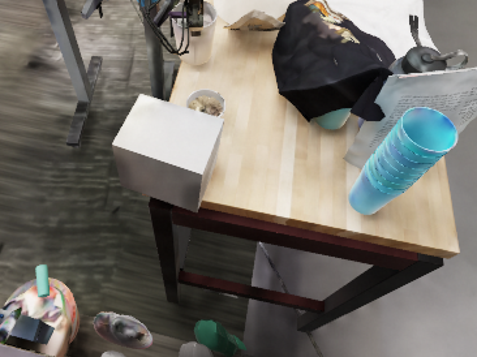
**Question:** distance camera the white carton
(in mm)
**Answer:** Depth: 658 millimetres.

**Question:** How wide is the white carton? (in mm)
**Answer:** About 189 millimetres.

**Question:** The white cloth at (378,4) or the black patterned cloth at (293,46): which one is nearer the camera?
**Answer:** The black patterned cloth is nearer the lens.

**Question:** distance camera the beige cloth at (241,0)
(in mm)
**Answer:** The depth is 998 millimetres.

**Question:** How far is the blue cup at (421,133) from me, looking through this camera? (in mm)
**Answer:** I'd estimate 616 millimetres.

